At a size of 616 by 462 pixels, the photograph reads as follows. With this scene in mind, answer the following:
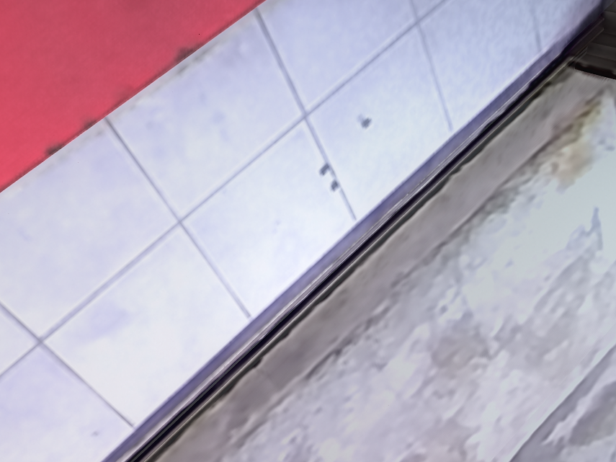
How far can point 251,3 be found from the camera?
0.751 m

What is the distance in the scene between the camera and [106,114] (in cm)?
70.6

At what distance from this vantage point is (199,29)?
721 millimetres

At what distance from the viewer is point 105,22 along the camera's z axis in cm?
63.2

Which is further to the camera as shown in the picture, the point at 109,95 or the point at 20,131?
the point at 109,95

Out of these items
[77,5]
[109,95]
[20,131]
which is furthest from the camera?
[109,95]

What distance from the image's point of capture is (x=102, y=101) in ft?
2.267

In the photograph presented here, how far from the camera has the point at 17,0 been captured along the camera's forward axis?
21.95 inches

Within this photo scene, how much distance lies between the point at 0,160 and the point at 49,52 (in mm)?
112

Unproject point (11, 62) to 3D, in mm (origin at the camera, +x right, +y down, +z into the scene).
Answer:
(-247, -140, 590)

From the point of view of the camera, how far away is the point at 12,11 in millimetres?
561

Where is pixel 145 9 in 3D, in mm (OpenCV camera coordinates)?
(-150, -205, 655)

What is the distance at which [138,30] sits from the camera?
66.5cm

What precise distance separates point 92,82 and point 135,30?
63 millimetres

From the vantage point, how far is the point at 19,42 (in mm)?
583

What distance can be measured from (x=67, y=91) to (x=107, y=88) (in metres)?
0.044

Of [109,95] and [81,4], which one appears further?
[109,95]

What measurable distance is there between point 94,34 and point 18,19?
0.250 ft

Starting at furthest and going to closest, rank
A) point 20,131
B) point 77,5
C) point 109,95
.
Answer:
point 109,95
point 20,131
point 77,5

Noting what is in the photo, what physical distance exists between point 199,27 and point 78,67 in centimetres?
13.7

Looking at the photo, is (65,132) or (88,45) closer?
(88,45)

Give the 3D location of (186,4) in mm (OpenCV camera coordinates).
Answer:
(-118, -219, 687)

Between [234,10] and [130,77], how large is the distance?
0.133 meters
